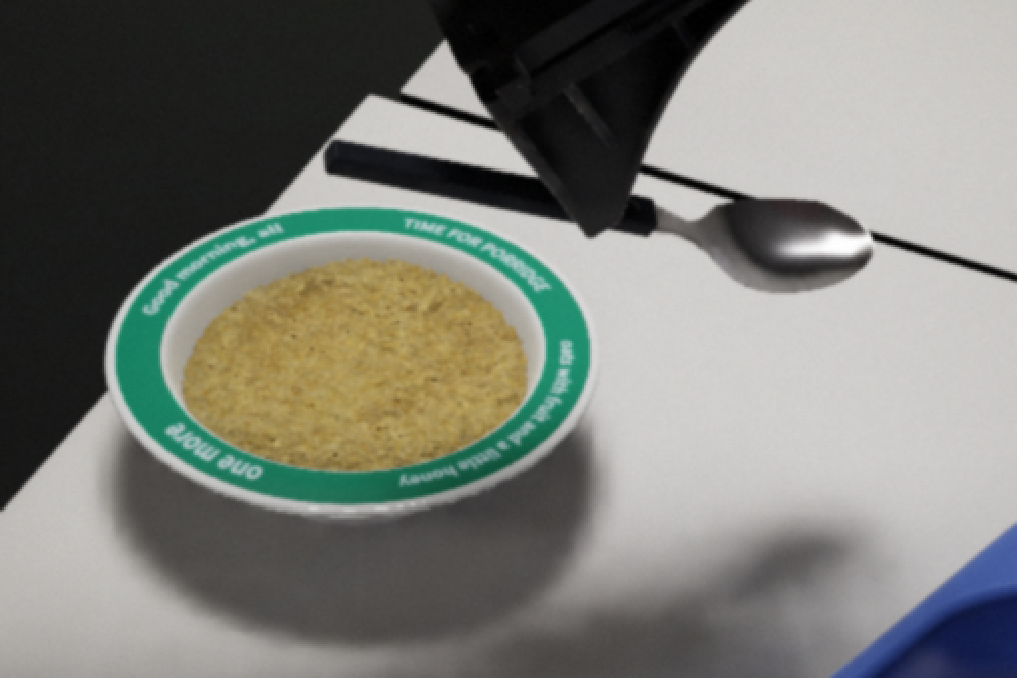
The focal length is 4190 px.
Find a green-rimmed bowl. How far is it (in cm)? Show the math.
Location: (189, 289)
Opposite edges: (110, 393), (597, 332)
Span in the image = sqrt((597 - 110)^2 + (393 - 332)^2) = 491 px
True span ≈ 16.6 cm
Distance = focal length * true span / span in the image = 4190 * 16.6 / 491 = 141.7 cm
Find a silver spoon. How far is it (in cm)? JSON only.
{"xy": [777, 243], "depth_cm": 137.3}
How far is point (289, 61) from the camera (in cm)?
290.4
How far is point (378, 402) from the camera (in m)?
1.414
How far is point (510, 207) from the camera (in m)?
1.320
